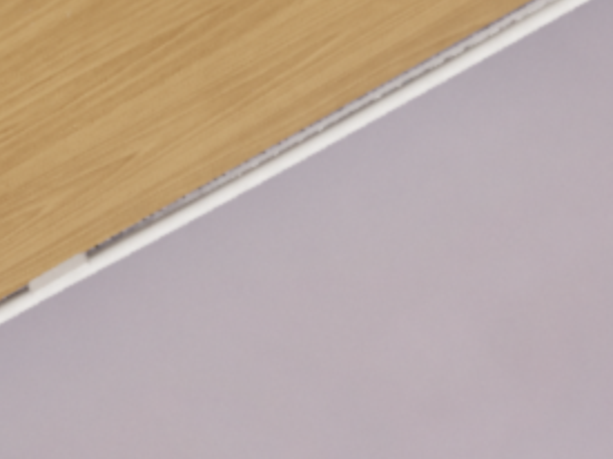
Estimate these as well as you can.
Looking at this photo, what's the depth of point (594, 54)?
[A] 792 millimetres [B] 1399 millimetres
[A]
Can you estimate how far point (594, 54) is from point (14, 379)?
[A] 314 millimetres [B] 168 millimetres [C] 587 millimetres
[A]
Distance of point (112, 448) from the lens?
[A] 3622 millimetres [B] 779 millimetres [C] 1301 millimetres [D] 2170 millimetres
[B]
How far off is point (12, 116) from whoever took this picture?
[A] 318 millimetres [B] 644 millimetres
[B]
How far is point (14, 379) from where the picture was taken?
[A] 516 millimetres [B] 798 millimetres
[B]
